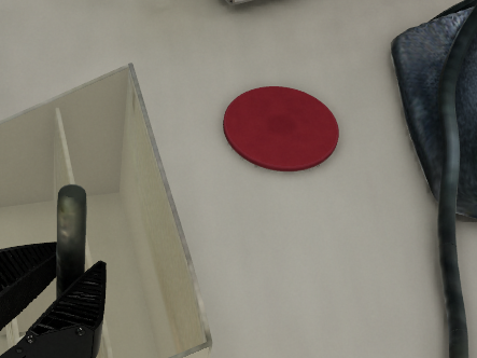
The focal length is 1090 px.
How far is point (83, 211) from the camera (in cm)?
52.7
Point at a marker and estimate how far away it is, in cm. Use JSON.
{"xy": [69, 237], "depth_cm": 53.7}
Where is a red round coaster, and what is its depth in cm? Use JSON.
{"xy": [258, 136], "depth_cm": 84.6}
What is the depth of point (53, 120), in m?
0.732
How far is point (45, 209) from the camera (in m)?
0.790
